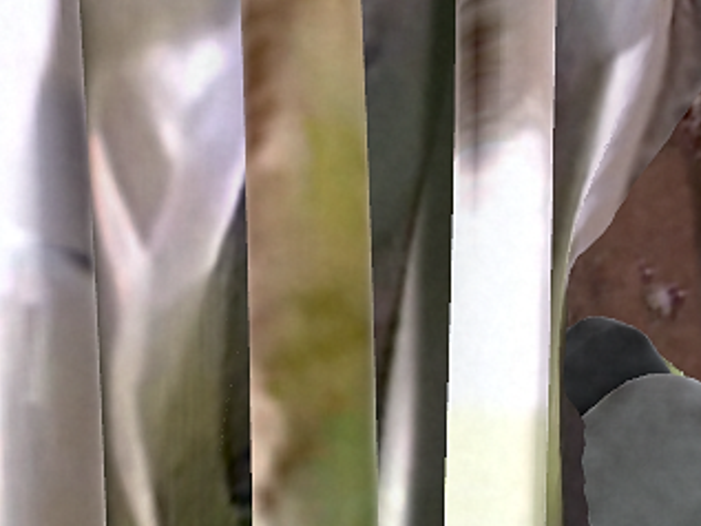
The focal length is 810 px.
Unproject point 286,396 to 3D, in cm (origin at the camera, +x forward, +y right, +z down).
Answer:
(11.0, -0.9, 1.9)

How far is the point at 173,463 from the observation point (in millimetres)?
138

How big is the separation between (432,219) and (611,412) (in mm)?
276

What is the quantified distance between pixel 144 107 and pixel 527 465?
89 millimetres

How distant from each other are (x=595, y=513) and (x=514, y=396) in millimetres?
268

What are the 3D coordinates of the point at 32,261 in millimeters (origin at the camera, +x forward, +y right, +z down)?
(107, -42, 0)

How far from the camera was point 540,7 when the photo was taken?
0.534 ft

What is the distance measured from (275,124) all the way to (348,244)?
20 mm

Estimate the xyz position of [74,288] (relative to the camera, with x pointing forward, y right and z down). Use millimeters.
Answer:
(111, -38, 4)

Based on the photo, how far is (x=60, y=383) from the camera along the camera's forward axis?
0.347 feet

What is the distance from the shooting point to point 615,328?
18.58 inches

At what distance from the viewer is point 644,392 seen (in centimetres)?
41.1

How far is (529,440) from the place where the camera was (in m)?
0.142

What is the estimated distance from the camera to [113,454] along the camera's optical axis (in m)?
0.125

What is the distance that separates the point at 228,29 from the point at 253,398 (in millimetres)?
64

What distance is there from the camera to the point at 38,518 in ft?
0.328

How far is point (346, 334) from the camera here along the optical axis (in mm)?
114

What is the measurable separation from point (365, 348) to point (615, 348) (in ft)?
1.238
